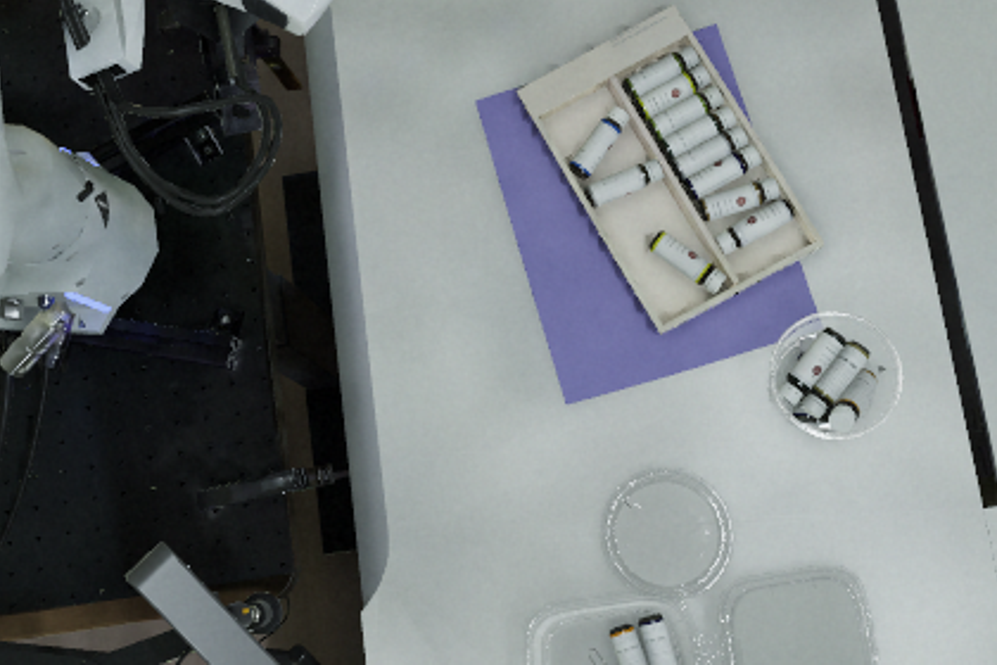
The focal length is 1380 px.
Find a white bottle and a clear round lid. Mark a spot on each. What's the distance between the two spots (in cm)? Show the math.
White bottle: pixel (701, 127), depth ≈ 136.2 cm
Clear round lid: pixel (637, 530), depth ≈ 130.7 cm
Offset across the image ≈ 39.3 cm
Depth offset = 136.2 − 130.7 = 5.5 cm
Straight-line distance = √(offset across the image² + depth offset²) = √(39.3² + 5.5²) = 39.7 cm
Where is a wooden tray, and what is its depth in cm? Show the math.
Location: (599, 79)
Edge pixels: (597, 47), (742, 289)
Size in pixels = √((742 − 597)² + (289 − 47)²) = 282 px
Physical size ≈ 28.1 cm
Distance = focal length × physical size ÷ size in pixels = 1380 × 28.1 ÷ 282 = 137.5 cm
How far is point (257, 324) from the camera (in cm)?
136.9
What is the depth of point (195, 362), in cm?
135.6
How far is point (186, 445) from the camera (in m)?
1.349
